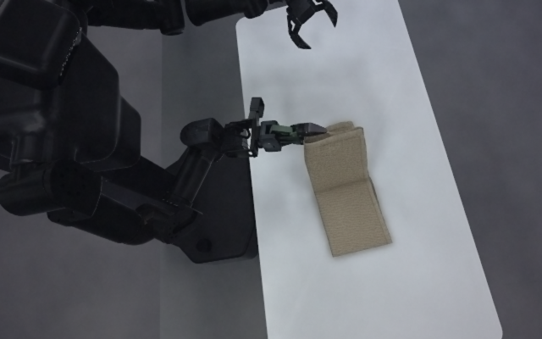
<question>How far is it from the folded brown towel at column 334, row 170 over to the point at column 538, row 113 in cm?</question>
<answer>146.0 cm</answer>
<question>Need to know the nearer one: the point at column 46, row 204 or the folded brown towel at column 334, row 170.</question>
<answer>the point at column 46, row 204</answer>
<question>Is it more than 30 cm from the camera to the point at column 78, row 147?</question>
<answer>yes</answer>
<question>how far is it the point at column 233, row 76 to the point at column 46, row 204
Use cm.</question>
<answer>173.0 cm</answer>
